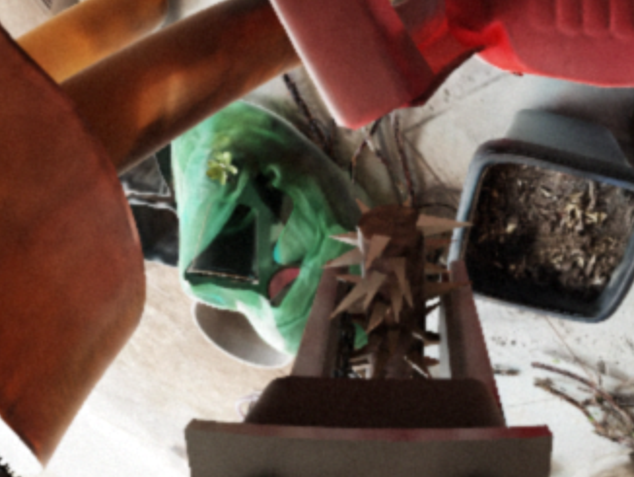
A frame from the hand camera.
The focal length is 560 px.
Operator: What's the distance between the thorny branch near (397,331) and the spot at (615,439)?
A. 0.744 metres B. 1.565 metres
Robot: B
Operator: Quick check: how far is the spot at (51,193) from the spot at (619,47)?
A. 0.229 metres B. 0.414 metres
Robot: B
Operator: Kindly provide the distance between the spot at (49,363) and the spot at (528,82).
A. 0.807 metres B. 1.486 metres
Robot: A
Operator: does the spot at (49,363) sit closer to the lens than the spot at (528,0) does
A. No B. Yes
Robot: B
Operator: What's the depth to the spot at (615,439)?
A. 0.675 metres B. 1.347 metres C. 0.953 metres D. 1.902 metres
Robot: B
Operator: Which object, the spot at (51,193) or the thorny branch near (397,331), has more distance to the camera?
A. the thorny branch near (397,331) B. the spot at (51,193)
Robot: B
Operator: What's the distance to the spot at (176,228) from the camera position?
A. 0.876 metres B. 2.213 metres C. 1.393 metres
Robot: C
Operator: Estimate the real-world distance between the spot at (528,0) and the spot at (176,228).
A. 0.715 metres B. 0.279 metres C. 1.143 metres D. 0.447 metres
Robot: C
